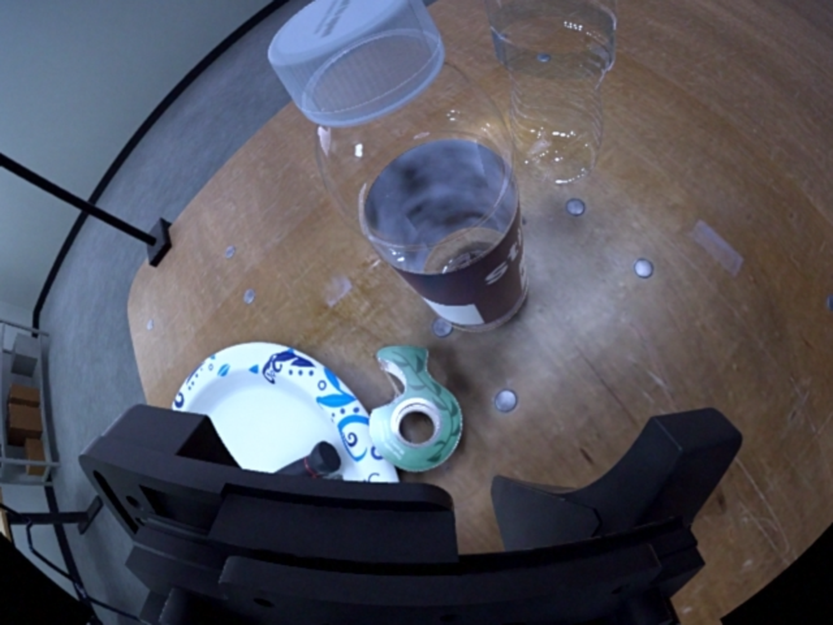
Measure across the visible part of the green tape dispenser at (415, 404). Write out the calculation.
True span ≈ 7.2 cm
Endpoints: (415, 346), (415, 471)
Span in pixels = 471 − 346 = 125 px
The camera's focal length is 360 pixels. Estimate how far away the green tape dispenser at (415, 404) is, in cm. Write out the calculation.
Distance from the camera = focal length × true span ÷ span in pixels = 360 × 7.2 ÷ 125 = 20.7 cm
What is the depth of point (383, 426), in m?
0.191
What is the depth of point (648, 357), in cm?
18.8
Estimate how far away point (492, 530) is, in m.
0.190
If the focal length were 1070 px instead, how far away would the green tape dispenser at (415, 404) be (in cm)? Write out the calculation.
Distance from the camera = focal length × true span ÷ span in pixels = 1070 × 7.2 ÷ 125 = 61.6 cm
